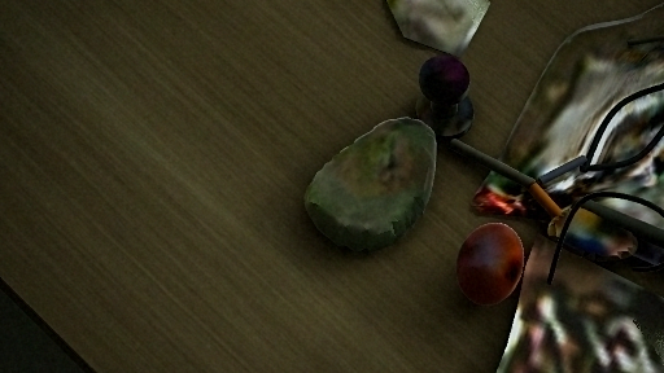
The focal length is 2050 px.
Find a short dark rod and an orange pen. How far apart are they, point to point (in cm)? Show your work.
Short dark rod: at (568, 169), depth: about 153.6 cm
Orange pen: at (550, 205), depth: about 151.8 cm
Offset across the image: about 3.1 cm
Depth offset = 153.6 - 151.8 = 1.8 cm
Straight-line distance = sqrt(offset across the image^2 + depth offset^2) = sqrt(3.1^2 + 1.8^2) = 3.6 cm
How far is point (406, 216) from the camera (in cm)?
150.5
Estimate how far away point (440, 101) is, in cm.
151.4
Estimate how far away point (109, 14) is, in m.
1.62
